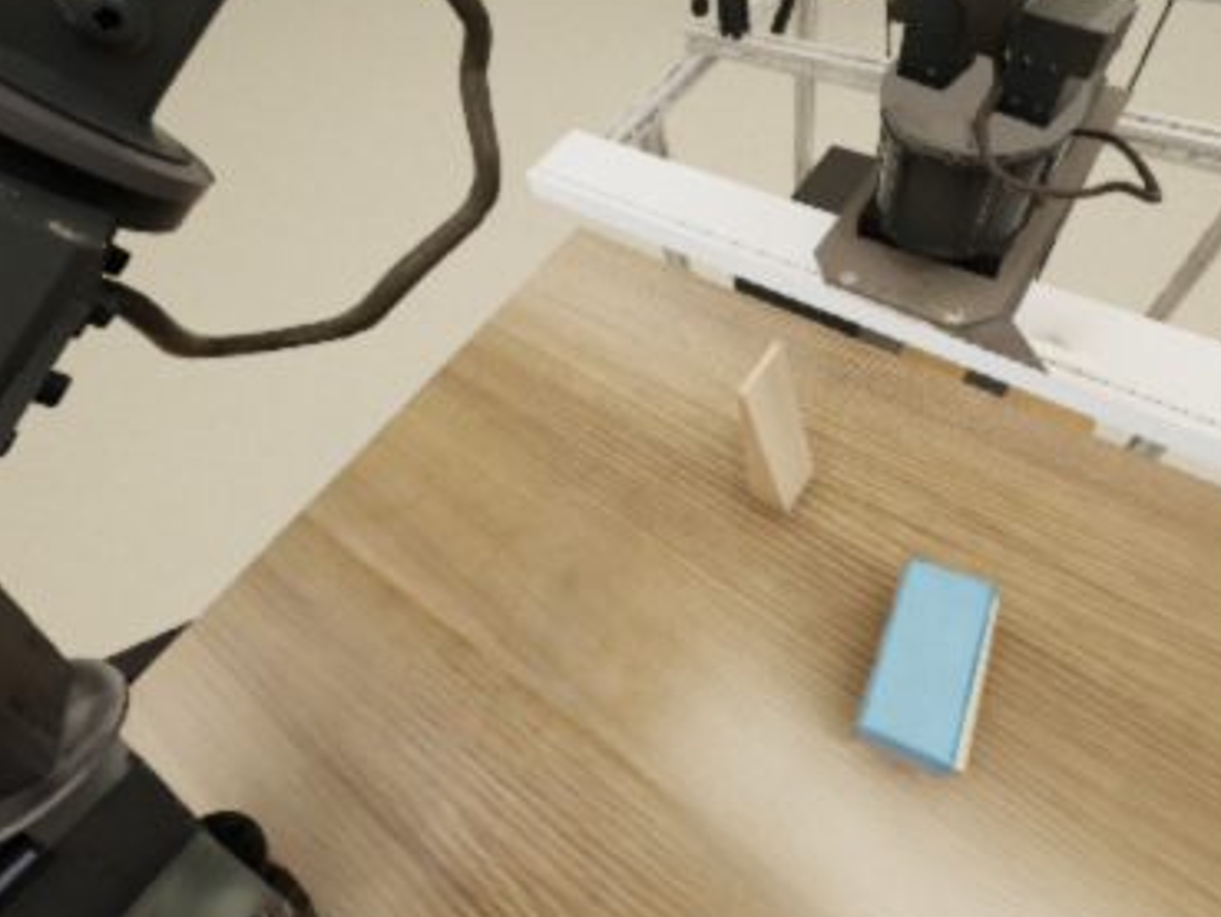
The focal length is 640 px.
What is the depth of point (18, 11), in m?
0.077
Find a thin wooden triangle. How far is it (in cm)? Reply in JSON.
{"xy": [769, 441], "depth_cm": 26.1}
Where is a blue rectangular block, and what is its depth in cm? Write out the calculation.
Position in the image: (898, 716)
Opposite edges: (899, 760), (957, 572)
Span in pixels = √((957 - 899)² + (760 - 572)²) = 197 px
Actual span ≈ 6.3 cm
Depth = focal length · actual span / span in pixels = 640 · 6.3 / 197 = 20.5 cm
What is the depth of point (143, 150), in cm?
8.8
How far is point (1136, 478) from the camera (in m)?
0.288
